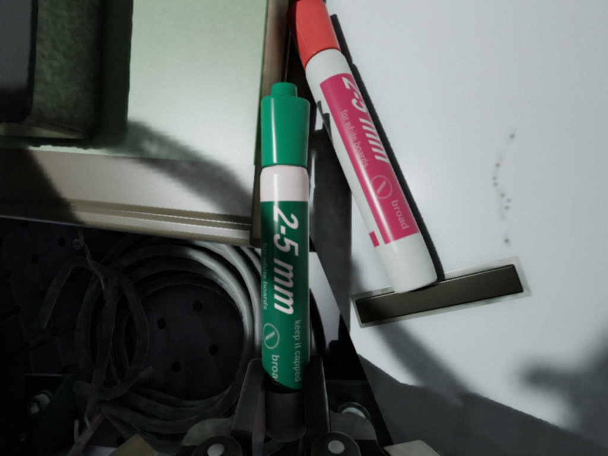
Give the depth of the dark grey cable coil at column 111, row 279 relative to the camera.
A. 29.3 centimeters B. 17.6 centimeters C. 48.8 centimeters D. 10.6 centimeters
=> B
How far are the dark grey cable coil at column 111, row 279 and the green marker at column 285, row 427 from each other?
A. 17.5 centimeters B. 5.6 centimeters C. 12.0 centimeters D. 8.2 centimeters
=> C
What is the distance between the spot at pixel column 14, row 95 and the spot at pixel column 537, row 329, measured point to point?
A. 11.0 centimeters B. 6.5 centimeters C. 18.5 centimeters
=> C
How far does the green marker at column 285, row 427 lie from the point of view of this shot?
A. 49.1 centimeters B. 11.4 centimeters C. 5.5 centimeters D. 23.7 centimeters
=> B
How far is it from the spot at pixel column 371, row 203 over to the spot at pixel column 447, row 306?
A. 2.2 centimeters B. 4.6 centimeters
=> B
